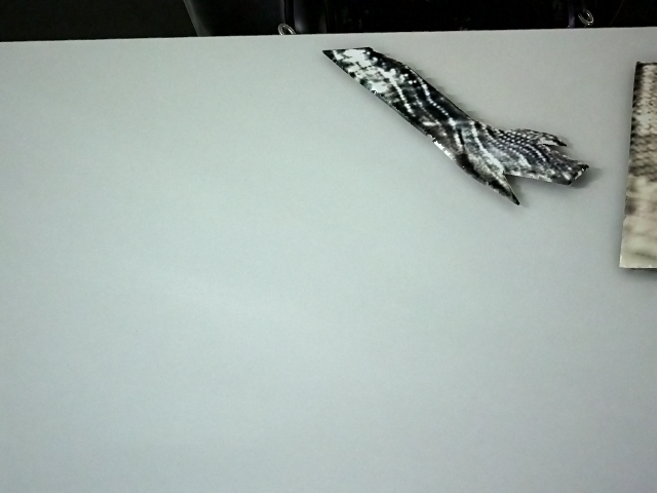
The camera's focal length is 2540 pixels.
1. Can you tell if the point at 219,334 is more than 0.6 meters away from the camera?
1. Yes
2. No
1.
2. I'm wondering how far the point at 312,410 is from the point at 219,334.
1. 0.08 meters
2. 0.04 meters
1.
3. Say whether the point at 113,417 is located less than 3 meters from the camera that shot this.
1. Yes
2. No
1.
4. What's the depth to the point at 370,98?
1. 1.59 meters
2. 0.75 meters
1.
